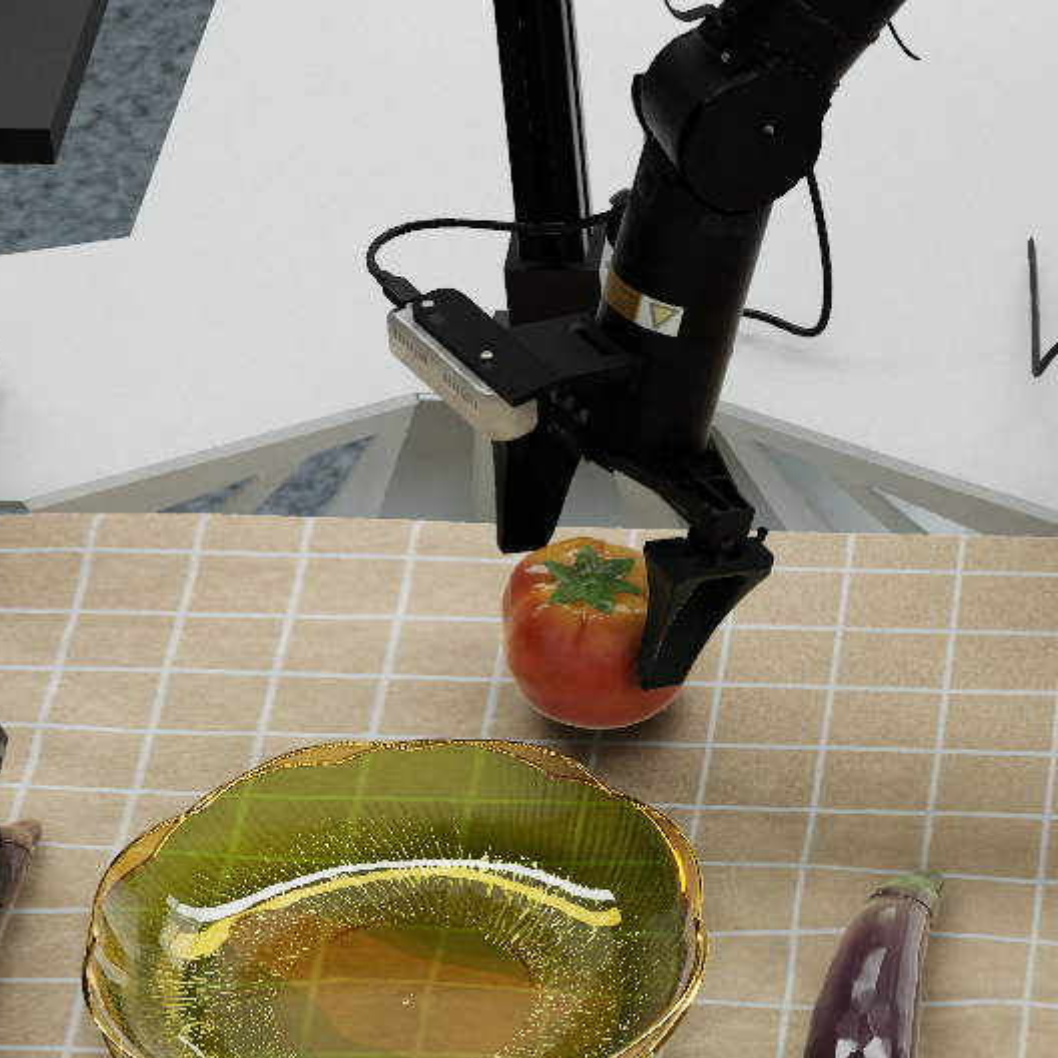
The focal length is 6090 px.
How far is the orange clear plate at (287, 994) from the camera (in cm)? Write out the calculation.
Real size ≈ 24.5 cm
Opposite edges: (88, 945), (703, 945)
Size in pixels = 703 − 88 = 615 px
Depth = focal length × real size / size in pixels = 6090 × 24.5 / 615 = 242.6 cm
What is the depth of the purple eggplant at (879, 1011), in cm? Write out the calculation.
Real size ≈ 4.0 cm
Opposite edges: (815, 1002), (919, 1017)
Size in pixels = √((919 − 815)² + (1017 − 1002)²) = 105 px
Depth = focal length × real size / size in pixels = 6090 × 4.0 / 105 = 232.0 cm
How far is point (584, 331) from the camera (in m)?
2.47
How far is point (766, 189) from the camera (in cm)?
242.0
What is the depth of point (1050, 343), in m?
2.72
